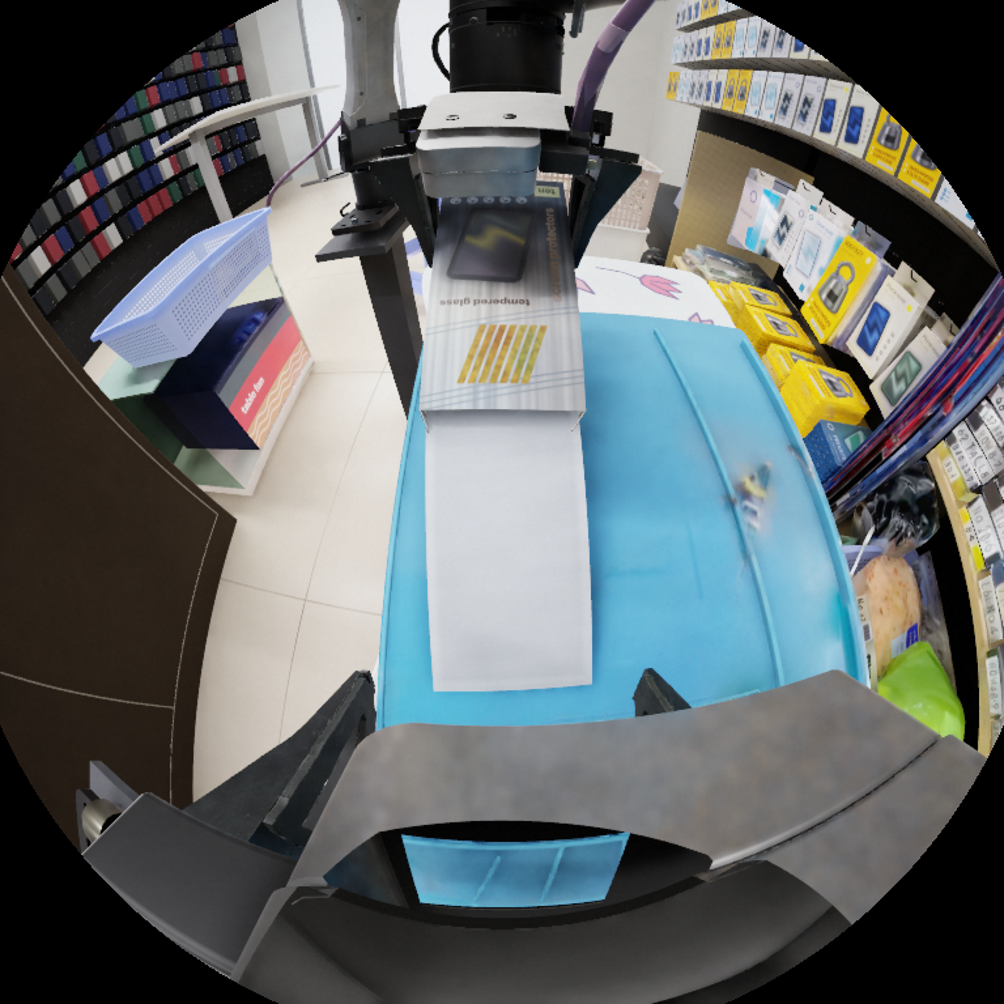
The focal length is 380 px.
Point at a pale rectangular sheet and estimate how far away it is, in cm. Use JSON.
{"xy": [526, 633], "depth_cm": 17.0}
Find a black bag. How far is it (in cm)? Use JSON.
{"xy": [896, 532], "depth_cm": 34.1}
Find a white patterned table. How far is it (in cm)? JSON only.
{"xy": [659, 296], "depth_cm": 33.1}
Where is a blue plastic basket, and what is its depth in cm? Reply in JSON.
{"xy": [150, 330], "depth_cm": 37.8}
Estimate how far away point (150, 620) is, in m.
0.442
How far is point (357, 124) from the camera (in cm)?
25.6
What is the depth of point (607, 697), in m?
0.165
